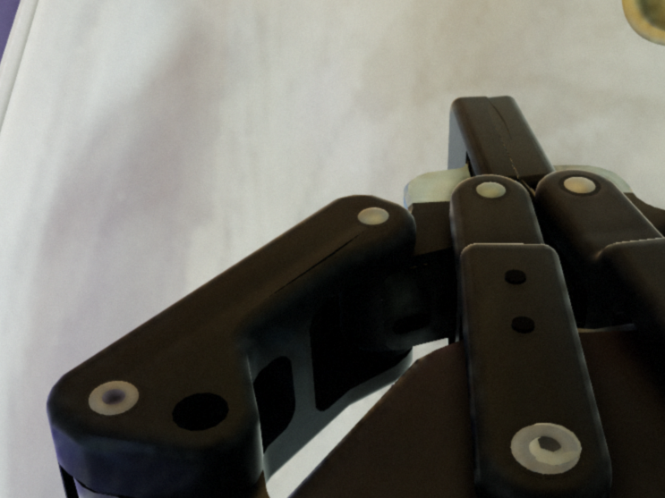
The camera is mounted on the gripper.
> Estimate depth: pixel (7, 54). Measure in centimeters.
89.9 centimeters
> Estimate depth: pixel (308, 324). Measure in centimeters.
11.1 centimeters
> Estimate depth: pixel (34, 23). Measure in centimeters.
92.3 centimeters
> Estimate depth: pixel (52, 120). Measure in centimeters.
70.2 centimeters
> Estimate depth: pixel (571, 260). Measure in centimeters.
11.8 centimeters
